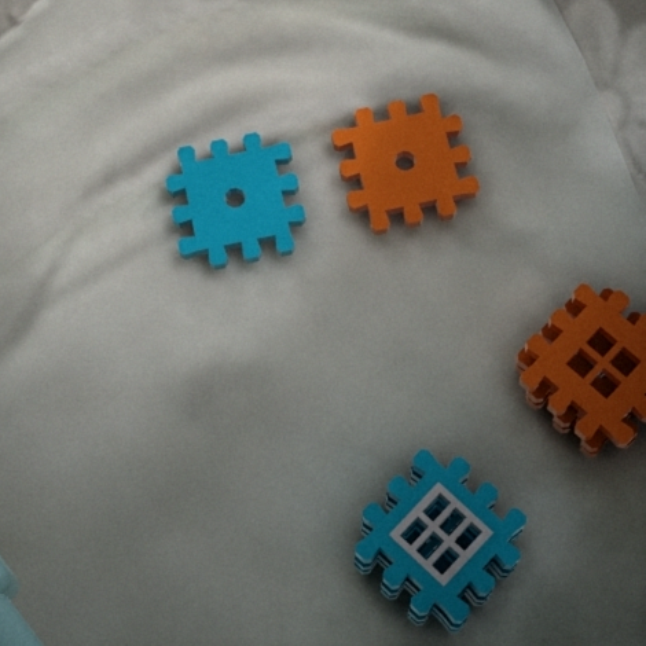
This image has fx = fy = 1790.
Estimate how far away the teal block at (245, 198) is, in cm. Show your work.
Physical span ≈ 4.8 cm
Opposite edges: (171, 213), (299, 188)
Span in the image = √((299 - 171)² + (213 - 188)²) = 130 px
Distance = focal length · physical span / span in the image = 1790 · 4.8 / 130 = 66.1 cm
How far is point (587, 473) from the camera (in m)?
0.627
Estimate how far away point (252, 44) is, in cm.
68.9
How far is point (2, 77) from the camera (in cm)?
69.2
